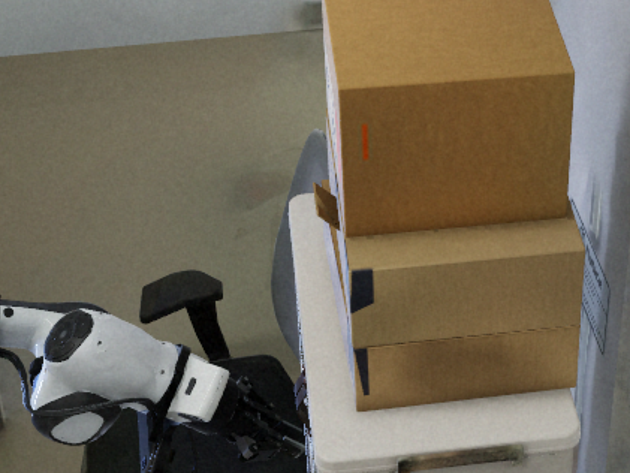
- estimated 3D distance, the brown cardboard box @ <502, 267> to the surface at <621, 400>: 0.59 meters
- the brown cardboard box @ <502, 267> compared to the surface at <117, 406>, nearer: the brown cardboard box @ <502, 267>
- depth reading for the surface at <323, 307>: 1.93 meters
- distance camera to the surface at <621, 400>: 2.19 meters
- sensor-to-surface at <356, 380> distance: 1.76 meters
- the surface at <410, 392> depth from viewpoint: 1.78 meters
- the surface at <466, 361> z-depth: 1.76 meters
